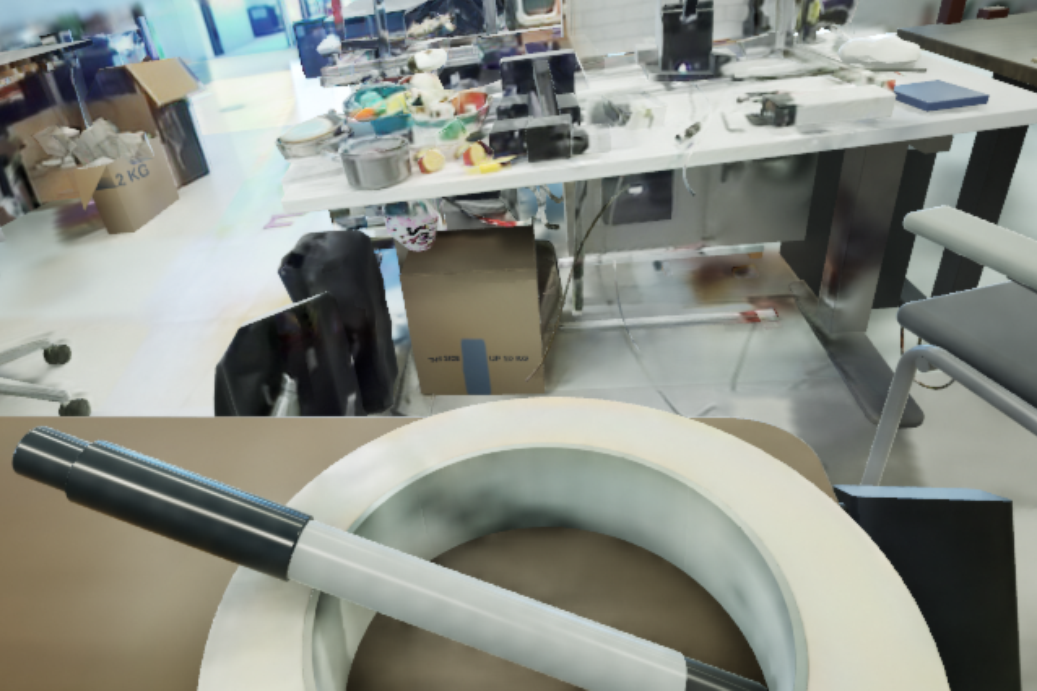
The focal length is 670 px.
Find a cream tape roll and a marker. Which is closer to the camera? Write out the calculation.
Cream tape roll: at (610, 469), depth: about 14.0 cm
Marker: at (345, 568), depth: about 11.2 cm
Comparison: 11.2 < 14.0
Closer: marker
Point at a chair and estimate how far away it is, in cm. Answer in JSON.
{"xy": [1016, 329], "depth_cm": 76.1}
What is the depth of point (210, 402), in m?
1.745
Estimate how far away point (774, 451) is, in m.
0.167
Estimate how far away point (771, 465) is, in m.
0.129
